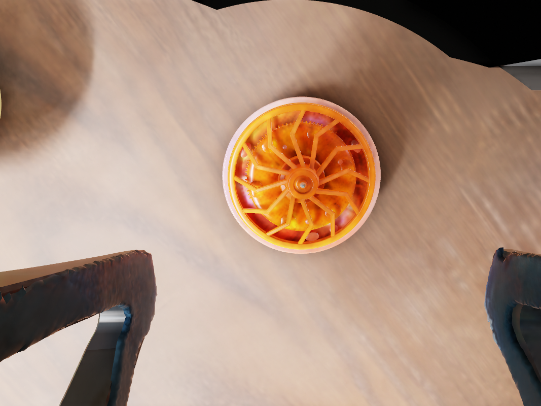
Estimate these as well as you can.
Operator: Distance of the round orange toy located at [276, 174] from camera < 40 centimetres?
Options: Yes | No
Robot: Yes
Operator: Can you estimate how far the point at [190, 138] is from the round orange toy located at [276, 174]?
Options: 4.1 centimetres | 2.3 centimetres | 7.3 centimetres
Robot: 4.1 centimetres
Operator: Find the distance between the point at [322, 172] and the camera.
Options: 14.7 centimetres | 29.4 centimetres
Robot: 14.7 centimetres
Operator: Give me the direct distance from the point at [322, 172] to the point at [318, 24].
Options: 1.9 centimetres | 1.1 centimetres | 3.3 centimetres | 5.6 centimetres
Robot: 5.6 centimetres
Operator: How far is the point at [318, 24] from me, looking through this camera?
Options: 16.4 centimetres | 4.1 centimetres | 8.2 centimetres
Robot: 16.4 centimetres
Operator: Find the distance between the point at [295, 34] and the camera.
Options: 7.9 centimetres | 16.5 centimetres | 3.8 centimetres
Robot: 16.5 centimetres
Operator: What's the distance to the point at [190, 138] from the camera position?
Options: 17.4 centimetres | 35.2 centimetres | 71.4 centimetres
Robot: 17.4 centimetres
